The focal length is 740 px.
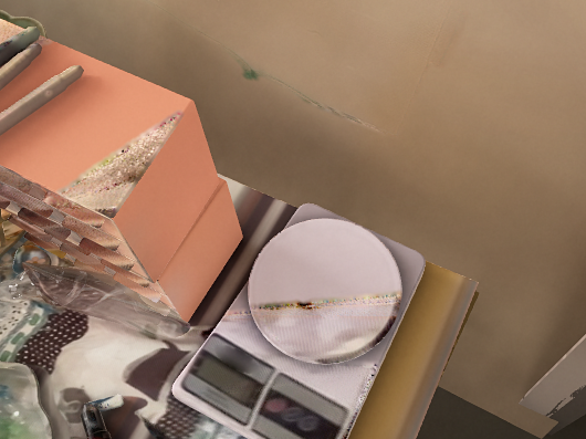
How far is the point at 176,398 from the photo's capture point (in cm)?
66.2

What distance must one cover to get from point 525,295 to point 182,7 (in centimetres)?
58.4

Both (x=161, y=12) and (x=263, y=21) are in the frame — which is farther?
(x=161, y=12)

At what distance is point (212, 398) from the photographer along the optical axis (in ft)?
2.110

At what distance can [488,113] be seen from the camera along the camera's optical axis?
77.5 cm

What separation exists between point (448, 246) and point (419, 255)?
0.332m

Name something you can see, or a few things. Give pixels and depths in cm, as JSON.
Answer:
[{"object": "clear bag", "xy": [125, 304], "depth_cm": 67.6}]

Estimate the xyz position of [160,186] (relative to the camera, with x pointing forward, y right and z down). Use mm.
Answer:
(520, -92, -23)

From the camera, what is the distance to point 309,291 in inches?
26.09

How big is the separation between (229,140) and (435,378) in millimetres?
545

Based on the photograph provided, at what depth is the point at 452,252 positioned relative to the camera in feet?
3.303

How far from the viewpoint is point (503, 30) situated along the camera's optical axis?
2.246 ft

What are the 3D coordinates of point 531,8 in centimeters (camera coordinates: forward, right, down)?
(65.1, 21.2, -18.8)

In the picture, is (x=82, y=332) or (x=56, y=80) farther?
(x=82, y=332)

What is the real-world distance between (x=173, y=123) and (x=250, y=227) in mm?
240

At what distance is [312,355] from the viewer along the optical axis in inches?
25.05

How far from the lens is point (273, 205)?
73.9cm

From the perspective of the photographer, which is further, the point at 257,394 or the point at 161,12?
the point at 161,12
